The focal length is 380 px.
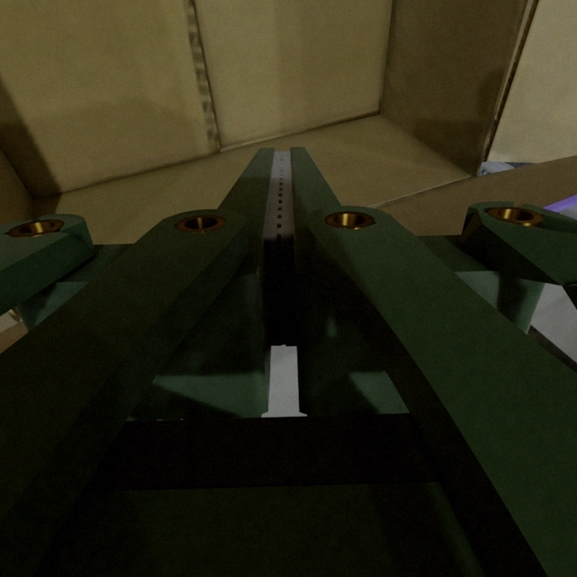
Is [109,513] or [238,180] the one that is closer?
[109,513]

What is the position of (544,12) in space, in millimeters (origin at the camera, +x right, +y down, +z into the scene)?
(161, -173, 241)

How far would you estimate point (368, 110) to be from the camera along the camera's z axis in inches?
15.86

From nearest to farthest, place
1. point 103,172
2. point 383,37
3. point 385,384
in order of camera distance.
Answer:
1. point 385,384
2. point 103,172
3. point 383,37

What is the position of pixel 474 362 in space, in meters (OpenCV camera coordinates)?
(0.012, 0.005, 0.023)

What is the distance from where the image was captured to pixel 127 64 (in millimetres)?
295

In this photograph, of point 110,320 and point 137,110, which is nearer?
point 110,320

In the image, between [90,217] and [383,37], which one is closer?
[90,217]

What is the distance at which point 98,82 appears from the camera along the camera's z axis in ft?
0.97

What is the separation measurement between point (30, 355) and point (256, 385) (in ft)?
0.10

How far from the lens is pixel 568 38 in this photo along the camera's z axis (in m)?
0.25

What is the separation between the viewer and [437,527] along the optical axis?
0.02 meters

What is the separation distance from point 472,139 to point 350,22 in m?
0.15

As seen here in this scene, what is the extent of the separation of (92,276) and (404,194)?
296 mm

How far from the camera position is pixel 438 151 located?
347 millimetres

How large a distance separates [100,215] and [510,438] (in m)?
0.34

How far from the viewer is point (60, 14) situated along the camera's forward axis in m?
0.27

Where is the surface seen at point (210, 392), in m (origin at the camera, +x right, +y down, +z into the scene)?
(-0.011, 0.015, 0.053)

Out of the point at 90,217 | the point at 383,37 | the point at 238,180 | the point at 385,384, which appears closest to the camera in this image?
the point at 385,384

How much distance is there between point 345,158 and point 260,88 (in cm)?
9.9

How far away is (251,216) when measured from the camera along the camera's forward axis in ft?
0.20

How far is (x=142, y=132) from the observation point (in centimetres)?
32.9

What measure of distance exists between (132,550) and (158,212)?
0.31m
